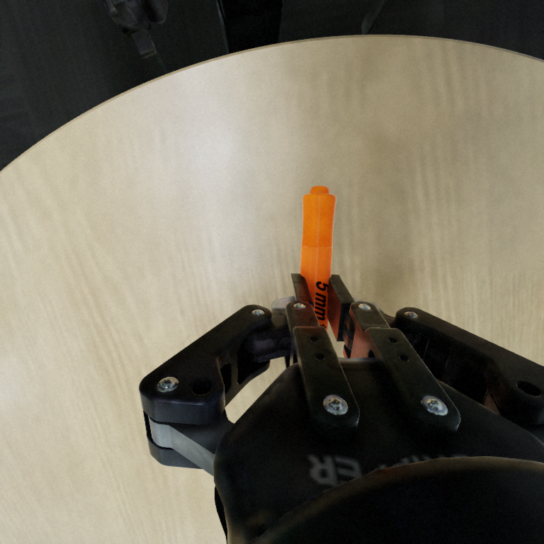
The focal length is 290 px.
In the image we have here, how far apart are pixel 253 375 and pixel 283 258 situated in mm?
118

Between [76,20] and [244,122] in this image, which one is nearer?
[244,122]

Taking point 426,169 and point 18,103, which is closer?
point 426,169

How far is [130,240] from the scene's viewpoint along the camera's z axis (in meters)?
0.21

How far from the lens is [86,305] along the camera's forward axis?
0.734ft

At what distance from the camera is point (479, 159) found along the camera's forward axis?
0.709ft

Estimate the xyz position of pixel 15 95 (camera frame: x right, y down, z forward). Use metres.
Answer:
(-0.720, -0.494, 0.817)

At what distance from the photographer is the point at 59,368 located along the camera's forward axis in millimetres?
234

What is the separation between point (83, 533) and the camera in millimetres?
273

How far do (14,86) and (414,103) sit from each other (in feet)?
3.59

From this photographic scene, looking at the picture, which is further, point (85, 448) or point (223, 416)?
point (85, 448)

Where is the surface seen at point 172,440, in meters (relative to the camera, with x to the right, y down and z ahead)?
(-0.028, 0.047, 0.082)

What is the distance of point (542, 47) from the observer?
0.87m

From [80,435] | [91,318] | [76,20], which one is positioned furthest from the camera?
[76,20]

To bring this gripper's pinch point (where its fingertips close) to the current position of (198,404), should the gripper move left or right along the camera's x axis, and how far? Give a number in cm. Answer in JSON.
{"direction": "left", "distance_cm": 4.4}

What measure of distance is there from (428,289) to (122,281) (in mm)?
241

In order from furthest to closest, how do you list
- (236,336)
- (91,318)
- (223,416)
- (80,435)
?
(80,435) > (91,318) > (236,336) > (223,416)

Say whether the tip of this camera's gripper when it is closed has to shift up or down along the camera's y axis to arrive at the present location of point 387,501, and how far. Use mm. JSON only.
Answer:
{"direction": "down", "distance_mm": 19}

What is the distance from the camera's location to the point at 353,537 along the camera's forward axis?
36mm

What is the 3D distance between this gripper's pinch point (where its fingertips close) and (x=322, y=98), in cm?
13.3

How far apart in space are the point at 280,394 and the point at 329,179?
0.17 metres

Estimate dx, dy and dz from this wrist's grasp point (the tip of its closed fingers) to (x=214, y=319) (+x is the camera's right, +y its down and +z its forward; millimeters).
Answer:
(-70, 27, 59)

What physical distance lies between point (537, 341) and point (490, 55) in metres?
0.23

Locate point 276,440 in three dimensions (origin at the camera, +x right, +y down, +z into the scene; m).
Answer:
(0.001, 0.040, 0.070)

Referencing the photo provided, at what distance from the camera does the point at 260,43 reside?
46.7 centimetres

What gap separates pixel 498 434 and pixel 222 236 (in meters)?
0.18

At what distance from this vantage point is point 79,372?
236 mm
